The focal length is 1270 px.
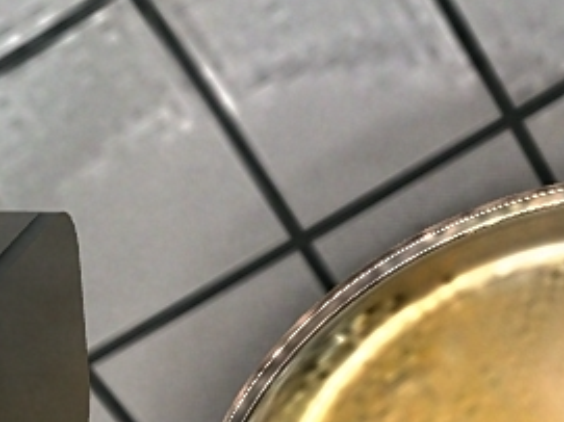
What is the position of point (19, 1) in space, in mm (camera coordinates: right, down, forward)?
(-37, -30, 185)

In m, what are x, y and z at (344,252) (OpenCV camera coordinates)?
(0.010, 0.007, 0.203)

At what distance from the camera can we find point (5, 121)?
0.191 metres

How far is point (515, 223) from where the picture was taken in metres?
0.198

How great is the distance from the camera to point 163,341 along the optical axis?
20.6cm

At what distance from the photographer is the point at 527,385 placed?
0.213 meters

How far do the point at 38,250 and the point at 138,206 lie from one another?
0.325ft

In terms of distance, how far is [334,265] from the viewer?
203 millimetres

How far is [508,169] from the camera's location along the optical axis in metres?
0.200

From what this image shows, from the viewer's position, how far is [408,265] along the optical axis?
0.625 ft

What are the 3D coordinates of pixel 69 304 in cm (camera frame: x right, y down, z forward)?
(-1.7, 0.8, 10.7)

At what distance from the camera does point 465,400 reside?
213mm

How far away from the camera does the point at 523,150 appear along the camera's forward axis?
7.85 inches
